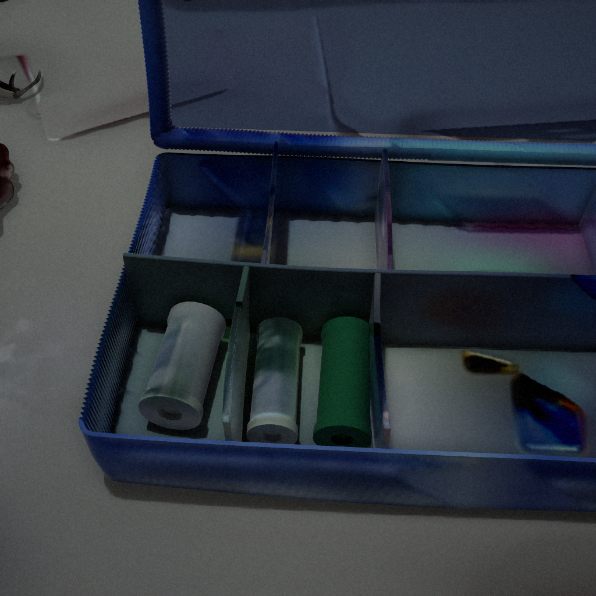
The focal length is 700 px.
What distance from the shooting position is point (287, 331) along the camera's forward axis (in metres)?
0.221

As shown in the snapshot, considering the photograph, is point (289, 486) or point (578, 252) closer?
point (289, 486)

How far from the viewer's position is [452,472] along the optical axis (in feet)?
0.611

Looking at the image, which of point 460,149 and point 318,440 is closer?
point 318,440

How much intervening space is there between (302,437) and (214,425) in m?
0.028

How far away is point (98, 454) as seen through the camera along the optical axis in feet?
0.636

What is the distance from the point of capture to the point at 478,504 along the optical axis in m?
0.198

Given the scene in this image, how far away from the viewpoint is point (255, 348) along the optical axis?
234 millimetres

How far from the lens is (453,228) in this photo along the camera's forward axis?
268 mm

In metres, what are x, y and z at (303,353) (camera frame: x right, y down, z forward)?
(0.002, 0.018, 0.232)

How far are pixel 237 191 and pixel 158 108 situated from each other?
0.044m

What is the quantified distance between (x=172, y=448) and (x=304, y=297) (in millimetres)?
63

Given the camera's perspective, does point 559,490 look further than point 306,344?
No

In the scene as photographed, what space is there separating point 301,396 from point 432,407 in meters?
0.041

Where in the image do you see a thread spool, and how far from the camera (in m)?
(160, 400), 0.203 m

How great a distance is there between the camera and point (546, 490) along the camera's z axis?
19.1cm

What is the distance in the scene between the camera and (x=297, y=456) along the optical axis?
0.607ft

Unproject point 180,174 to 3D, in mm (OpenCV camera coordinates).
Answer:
(-45, -47, 266)
